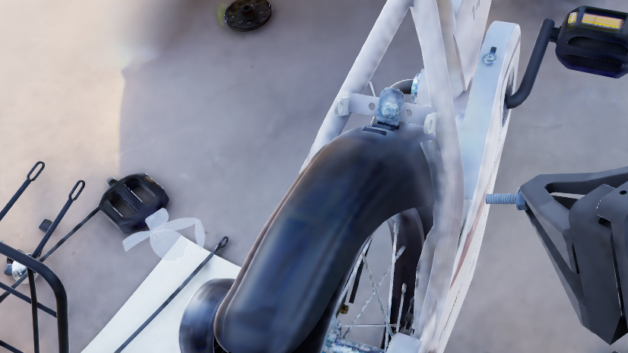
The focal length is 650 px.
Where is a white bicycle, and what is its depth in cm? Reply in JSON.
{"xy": [274, 311], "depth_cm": 34.3}
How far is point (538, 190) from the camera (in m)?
0.318
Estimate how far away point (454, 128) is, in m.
0.459
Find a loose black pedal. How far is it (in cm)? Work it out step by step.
Pixel: (118, 187)
Opposite edges: (109, 220), (151, 178)
Apparent size = √((151 − 109)² + (220 − 178)²) = 59 px
Real size ≈ 7.5 cm
Depth = focal length × real size / apparent size = 650 × 7.5 / 59 = 82.6 cm
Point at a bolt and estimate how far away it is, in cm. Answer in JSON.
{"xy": [521, 205], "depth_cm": 33.1}
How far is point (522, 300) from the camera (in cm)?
72.1
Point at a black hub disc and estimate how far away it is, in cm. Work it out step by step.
Pixel: (248, 16)
Opposite edges: (225, 21), (271, 5)
Apparent size = √((271 − 225)² + (21 − 5)²) = 49 px
Real size ≈ 7.5 cm
Depth = focal length × real size / apparent size = 650 × 7.5 / 49 = 99.5 cm
